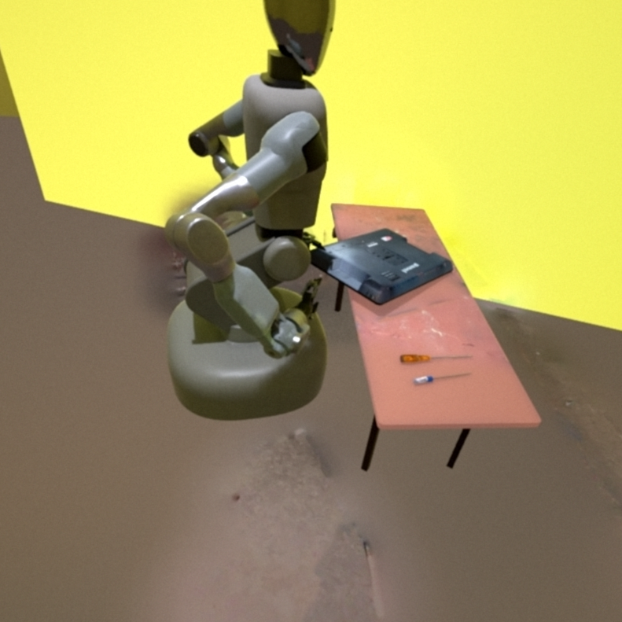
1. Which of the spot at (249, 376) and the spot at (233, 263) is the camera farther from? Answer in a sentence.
The spot at (249, 376) is farther.
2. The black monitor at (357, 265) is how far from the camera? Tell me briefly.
Looks like 1.53 metres.
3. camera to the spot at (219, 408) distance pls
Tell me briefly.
Estimated at 1.53 metres.
